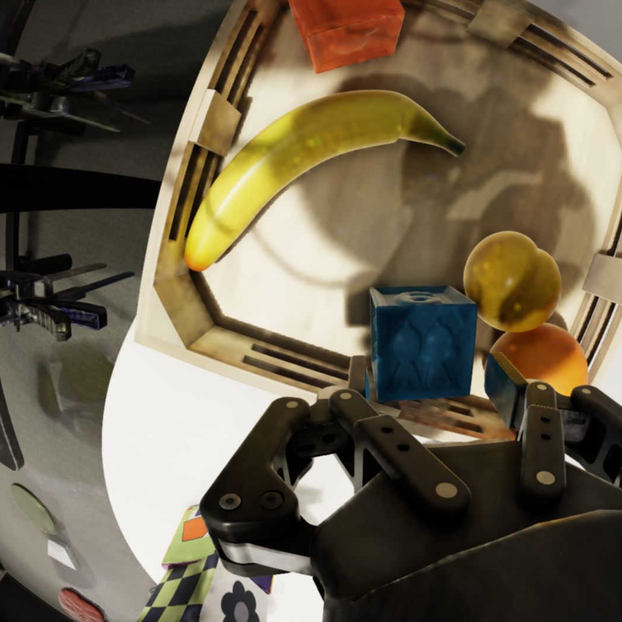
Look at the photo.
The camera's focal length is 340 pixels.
(1) is the camera less than 8 centimetres away from the yellow toy banana at 273,165
Reply YES or NO.
Solution: NO
(2) is the camera less than 25 centimetres away from the red toy cube at 341,14
Reply YES or NO.
Solution: YES
(3) is the camera less than 17 centimetres away from pixel 467,476
Reply YES or NO.
Solution: YES
(4) is the camera less than 25 centimetres away from the blue toy block at 411,351
Reply YES or NO.
Solution: YES
